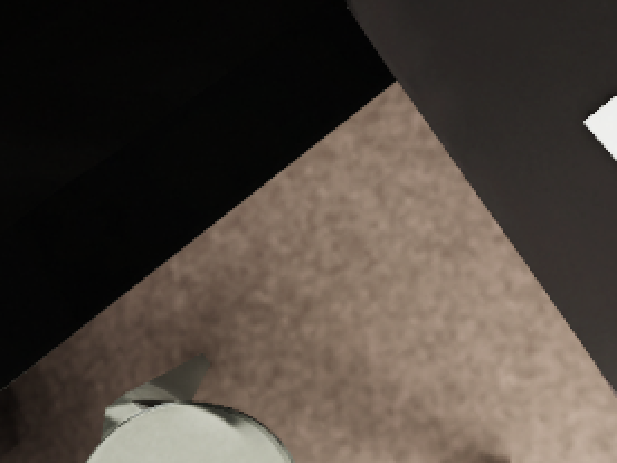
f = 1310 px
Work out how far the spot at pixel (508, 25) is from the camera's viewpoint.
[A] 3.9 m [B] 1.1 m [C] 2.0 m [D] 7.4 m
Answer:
B
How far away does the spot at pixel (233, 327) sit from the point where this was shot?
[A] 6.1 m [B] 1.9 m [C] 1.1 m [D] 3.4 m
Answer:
B
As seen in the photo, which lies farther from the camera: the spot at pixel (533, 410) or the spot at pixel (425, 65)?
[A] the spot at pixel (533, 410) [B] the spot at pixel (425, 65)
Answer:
A
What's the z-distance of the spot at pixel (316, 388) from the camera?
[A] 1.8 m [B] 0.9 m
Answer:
A
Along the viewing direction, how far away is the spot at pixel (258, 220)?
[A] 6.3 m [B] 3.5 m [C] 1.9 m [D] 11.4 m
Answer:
C
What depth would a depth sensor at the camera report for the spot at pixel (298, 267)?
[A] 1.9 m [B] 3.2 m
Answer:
A
